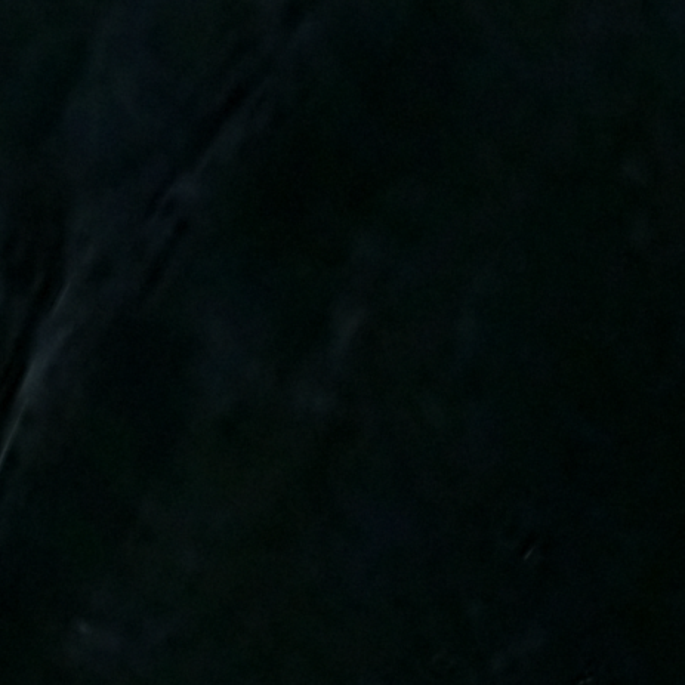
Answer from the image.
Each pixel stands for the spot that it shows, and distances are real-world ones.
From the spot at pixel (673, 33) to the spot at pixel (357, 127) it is 2 inches.
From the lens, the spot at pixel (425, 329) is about 4 inches away.
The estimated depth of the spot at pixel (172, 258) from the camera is 4 inches.
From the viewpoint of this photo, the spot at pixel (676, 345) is 4 inches away.
